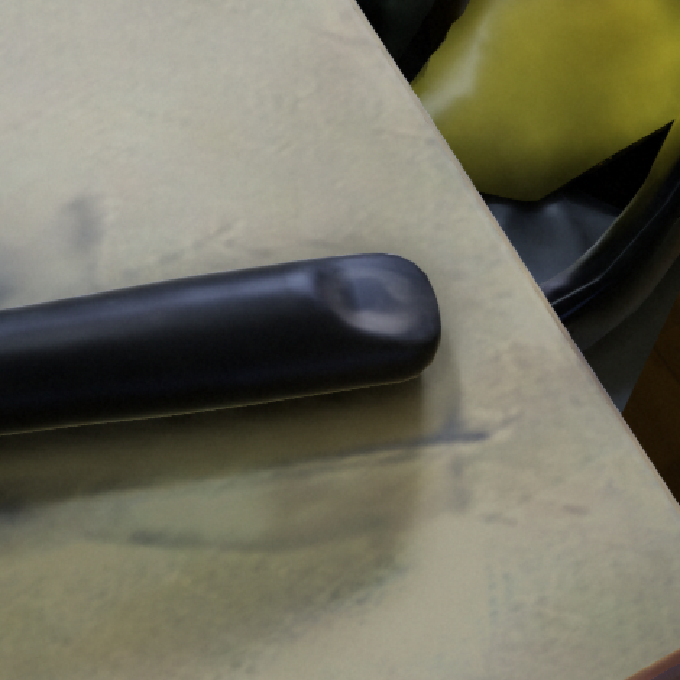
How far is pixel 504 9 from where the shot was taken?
4.110 ft

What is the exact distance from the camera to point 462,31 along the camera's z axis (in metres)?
1.252

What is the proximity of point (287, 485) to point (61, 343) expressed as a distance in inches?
2.44

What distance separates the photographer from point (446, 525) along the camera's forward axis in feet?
2.675

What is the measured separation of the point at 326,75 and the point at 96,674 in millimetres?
150

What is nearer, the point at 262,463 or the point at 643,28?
the point at 262,463

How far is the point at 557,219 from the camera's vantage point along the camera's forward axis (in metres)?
1.246

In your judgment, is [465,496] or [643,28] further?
[643,28]

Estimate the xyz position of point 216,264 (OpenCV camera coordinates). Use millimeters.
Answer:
(-28, -17, 832)

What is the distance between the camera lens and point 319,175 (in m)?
0.839

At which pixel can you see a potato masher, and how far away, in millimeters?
[362, 321], 806 millimeters

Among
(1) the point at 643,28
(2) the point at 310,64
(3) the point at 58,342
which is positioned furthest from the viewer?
(1) the point at 643,28

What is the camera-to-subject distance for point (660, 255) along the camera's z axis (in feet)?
3.968

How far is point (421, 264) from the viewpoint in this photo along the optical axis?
0.834 metres

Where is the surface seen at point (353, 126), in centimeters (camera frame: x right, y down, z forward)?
(0.3, -4.9, 84.3)

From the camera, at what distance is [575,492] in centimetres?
81.9

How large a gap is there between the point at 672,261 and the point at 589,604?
1.419 feet
